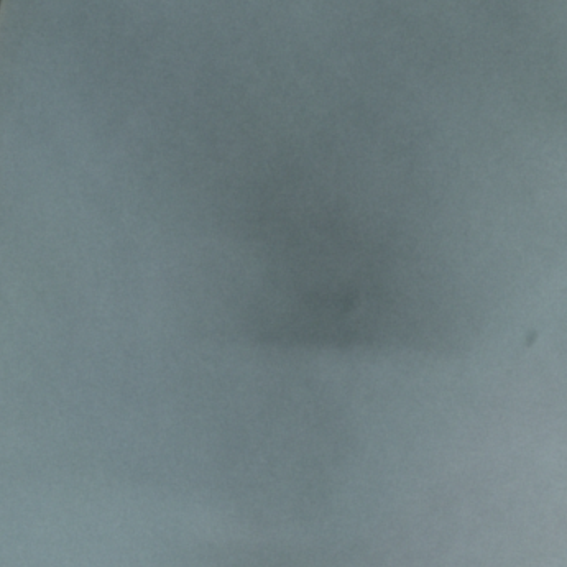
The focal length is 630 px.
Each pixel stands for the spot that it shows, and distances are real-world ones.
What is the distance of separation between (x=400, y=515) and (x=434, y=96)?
4.23 inches

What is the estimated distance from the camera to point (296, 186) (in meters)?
0.118

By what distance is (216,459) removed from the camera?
14.5cm

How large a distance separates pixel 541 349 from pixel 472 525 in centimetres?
5.9

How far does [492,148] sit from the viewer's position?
118 millimetres

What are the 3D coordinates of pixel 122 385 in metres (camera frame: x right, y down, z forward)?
(-0.035, 0.022, 0.134)

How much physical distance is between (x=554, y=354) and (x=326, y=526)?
74 mm

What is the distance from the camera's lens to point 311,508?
0.154 meters

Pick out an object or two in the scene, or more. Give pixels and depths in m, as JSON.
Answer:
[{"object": "white paper sheet", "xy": [362, 217], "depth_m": 0.122}]

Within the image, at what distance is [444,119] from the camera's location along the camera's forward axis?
11.5 centimetres

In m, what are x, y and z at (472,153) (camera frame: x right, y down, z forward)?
(0.036, -0.026, 0.118)

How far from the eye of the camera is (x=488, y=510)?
16.2 centimetres

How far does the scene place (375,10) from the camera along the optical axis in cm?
10.5

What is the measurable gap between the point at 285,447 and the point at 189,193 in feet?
0.210

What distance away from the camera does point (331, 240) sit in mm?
124
